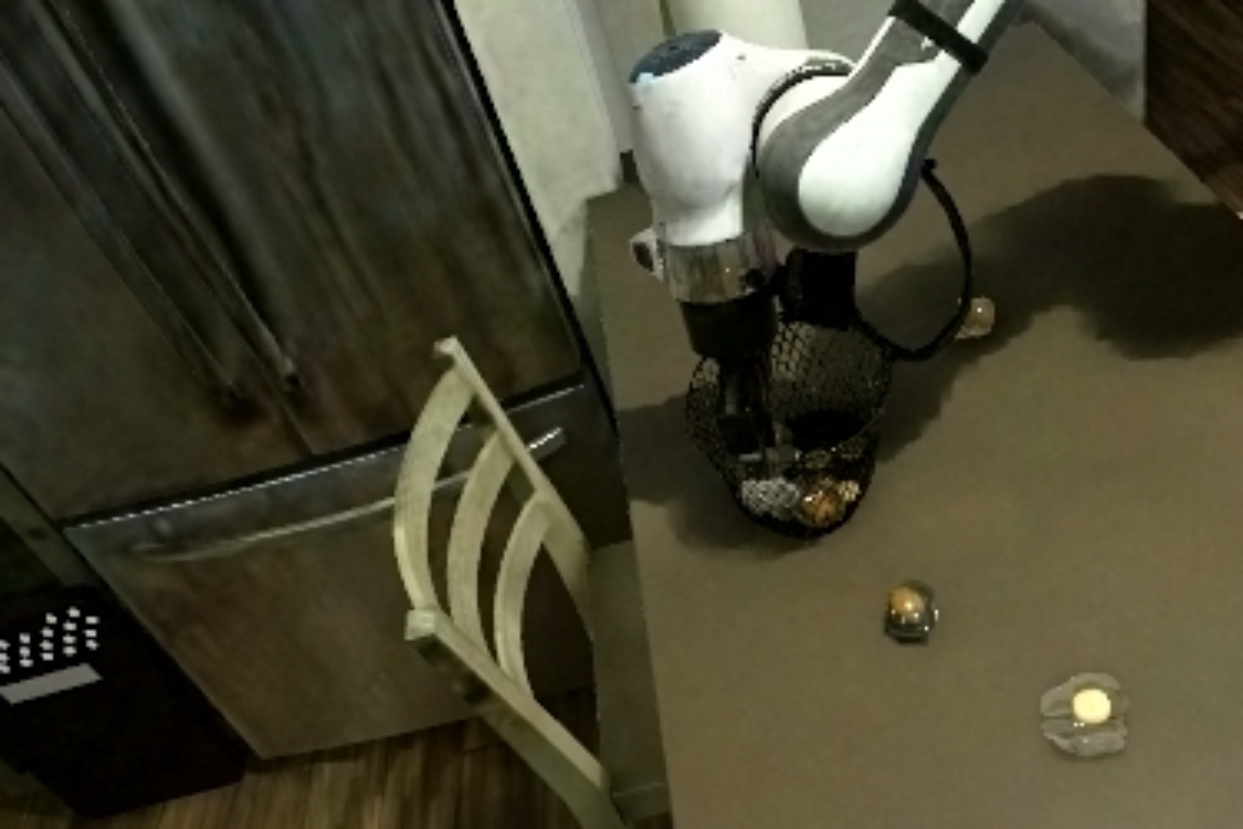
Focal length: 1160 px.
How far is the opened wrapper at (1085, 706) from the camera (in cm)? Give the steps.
True size ≈ 5.5 cm
Edges: (1085, 673), (1085, 756)
Apparent size = 756 − 673 = 83 px
Depth = focal length × true size ÷ apparent size = 1160 × 5.5 ÷ 83 = 76.9 cm
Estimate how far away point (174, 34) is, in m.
1.274
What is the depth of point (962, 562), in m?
0.908
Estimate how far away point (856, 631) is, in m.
0.886
